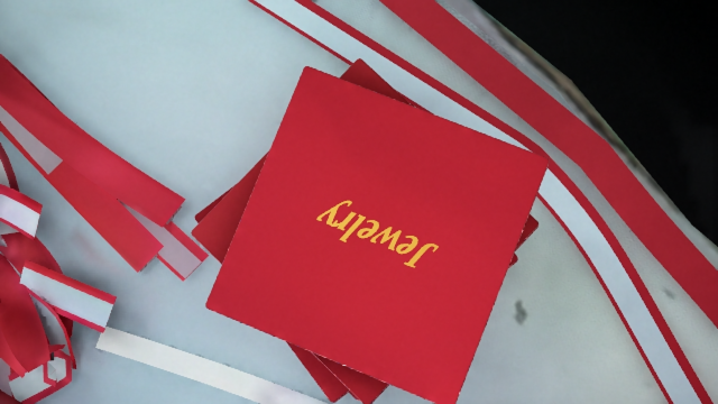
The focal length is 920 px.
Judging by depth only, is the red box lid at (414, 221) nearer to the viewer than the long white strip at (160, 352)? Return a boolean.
True
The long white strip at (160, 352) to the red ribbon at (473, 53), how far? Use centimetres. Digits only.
18.7
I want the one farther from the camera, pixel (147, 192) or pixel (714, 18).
pixel (714, 18)
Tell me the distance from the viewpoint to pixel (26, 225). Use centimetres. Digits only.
37.9
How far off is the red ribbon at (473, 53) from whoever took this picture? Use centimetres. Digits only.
39.8
